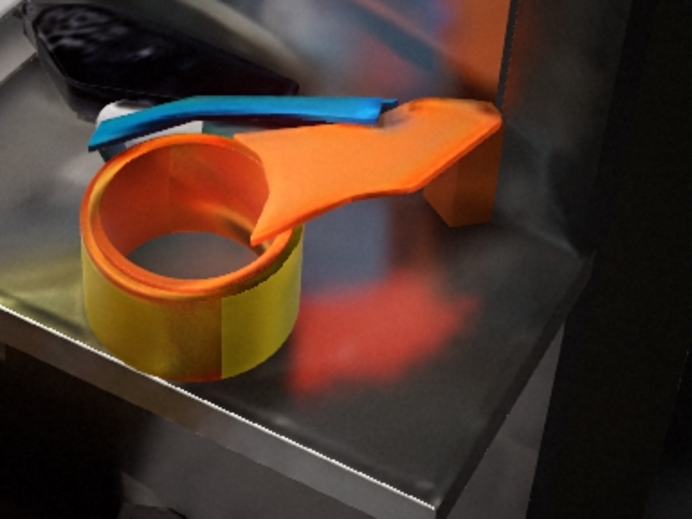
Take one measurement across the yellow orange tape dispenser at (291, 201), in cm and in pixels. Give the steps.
Physical size ≈ 9.5 cm
Opposite edges: (291, 97), (291, 331)
Apparent size = 331 - 97 = 234 px
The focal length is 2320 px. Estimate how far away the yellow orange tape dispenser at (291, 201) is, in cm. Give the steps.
Distance = focal length * physical size / apparent size = 2320 * 9.5 / 234 = 94.2 cm
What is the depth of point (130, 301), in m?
0.900
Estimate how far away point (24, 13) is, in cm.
102.5
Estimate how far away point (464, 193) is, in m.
0.974
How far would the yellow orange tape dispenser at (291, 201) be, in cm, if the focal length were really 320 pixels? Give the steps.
Distance = focal length * physical size / apparent size = 320 * 9.5 / 234 = 13.0 cm
